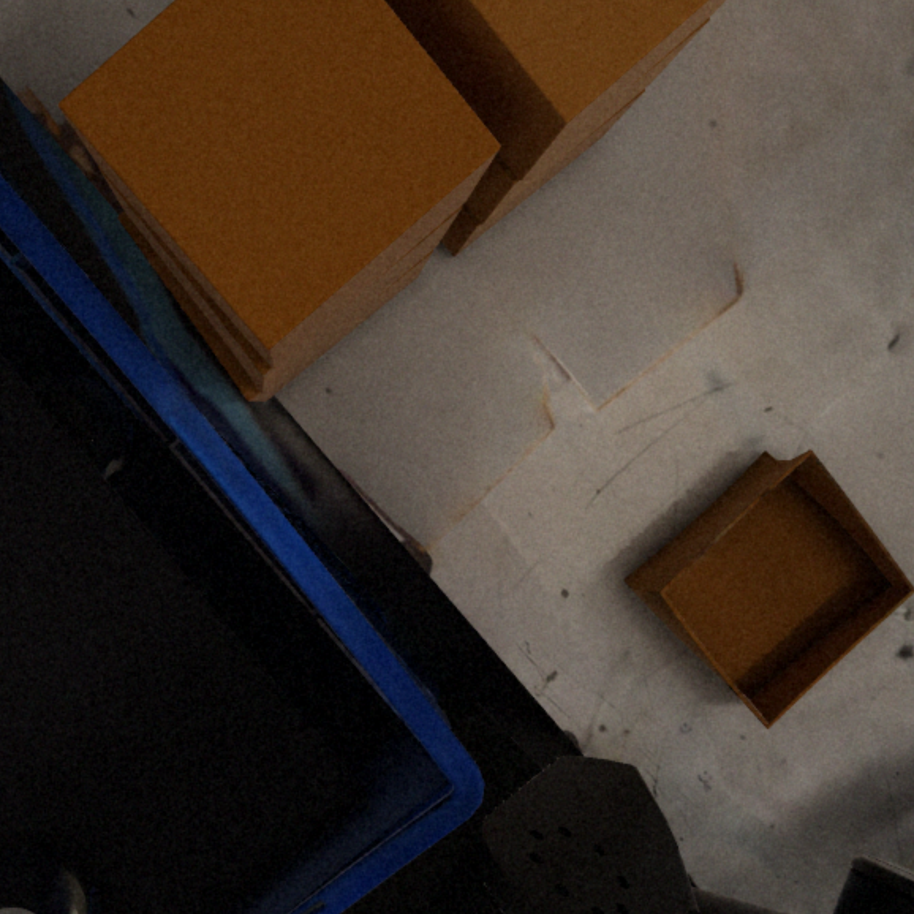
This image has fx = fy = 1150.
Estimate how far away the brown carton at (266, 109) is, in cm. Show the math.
Physical size ≈ 13.6 cm
Opposite edges: (173, 1), (396, 260)
Apparent size = √((396 - 173)² + (260 - 1)²) = 342 px
Distance = focal length · physical size / apparent size = 1150 · 13.6 / 342 = 45.7 cm
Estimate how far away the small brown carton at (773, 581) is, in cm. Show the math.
Physical size ≈ 14.3 cm
Opposite edges: (695, 654), (855, 506)
Apparent size = √((855 - 695)² + (654 - 506)²) = 218 px
Distance = focal length · physical size / apparent size = 1150 · 14.3 / 218 = 75.4 cm
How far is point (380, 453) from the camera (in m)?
0.783
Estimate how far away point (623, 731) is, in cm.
81.5
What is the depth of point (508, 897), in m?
0.389
